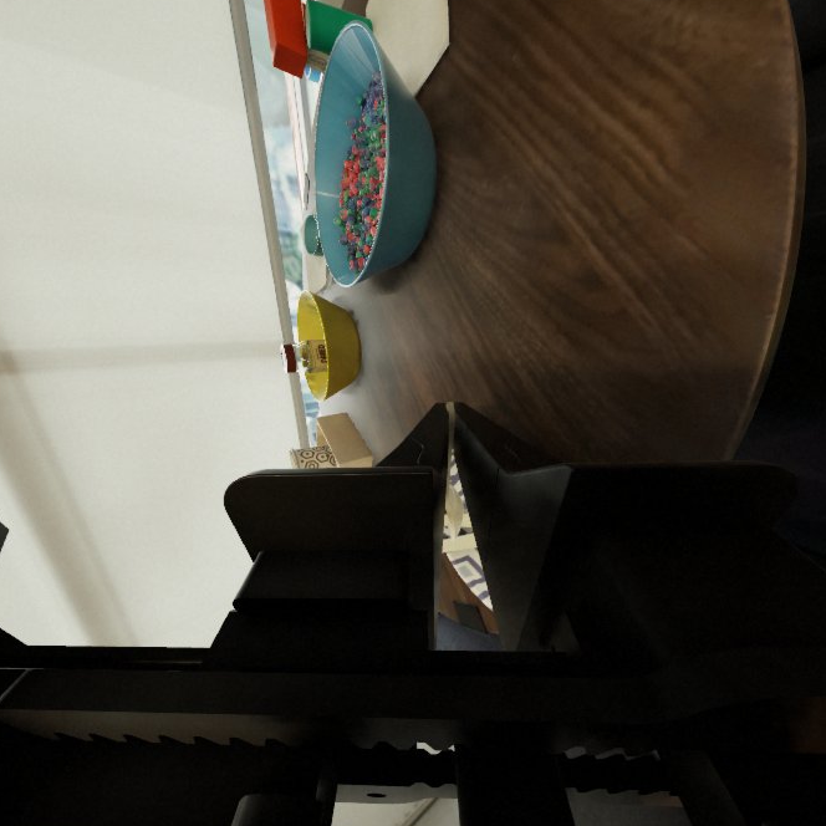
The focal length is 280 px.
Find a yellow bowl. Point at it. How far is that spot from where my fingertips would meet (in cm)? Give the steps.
Where the fingertips would meet: pixel (448, 415), depth ≈ 11.0 cm
Yellow bowl: pixel (340, 362), depth ≈ 40.9 cm
Ahead = object depth - fingertip depth = 40.9 - 11.0 = 29.9 cm
Right of the fingertips ≈ -11.8 cm
Down from the fingertips ≈ -8.1 cm
Total distance = sqrt(ahead^2 + right^2 + down^2) = sqrt(29.9^2 + (-11.8)^2 + (-8.1)^2) = 33.1 cm
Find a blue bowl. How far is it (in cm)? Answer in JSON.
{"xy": [341, 98], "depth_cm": 25.8}
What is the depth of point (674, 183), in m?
0.125
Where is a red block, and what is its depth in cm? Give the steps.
Pixel: (292, 39)
Opposite edges: (266, 21), (302, 17)
Size in the image = sqrt((302 - 266)^2 + (21 - 17)^2) = 36 px
Real size ≈ 3.5 cm
Depth = focal length * real size / size in the image = 280 * 3.5 / 36 = 27.2 cm
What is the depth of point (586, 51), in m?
0.143
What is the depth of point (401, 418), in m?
0.379
